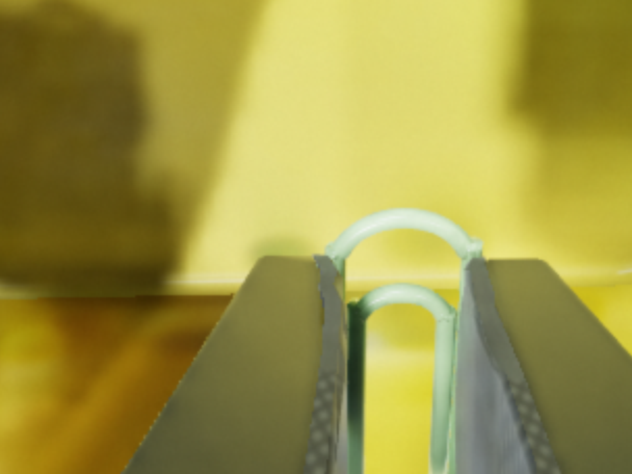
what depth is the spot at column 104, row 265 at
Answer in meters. 0.17 m
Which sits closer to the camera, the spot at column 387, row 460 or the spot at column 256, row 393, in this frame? the spot at column 256, row 393
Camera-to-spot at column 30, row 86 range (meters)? 0.16 m
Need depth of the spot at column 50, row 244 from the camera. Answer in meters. 0.17 m
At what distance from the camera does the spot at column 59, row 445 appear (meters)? 0.15 m
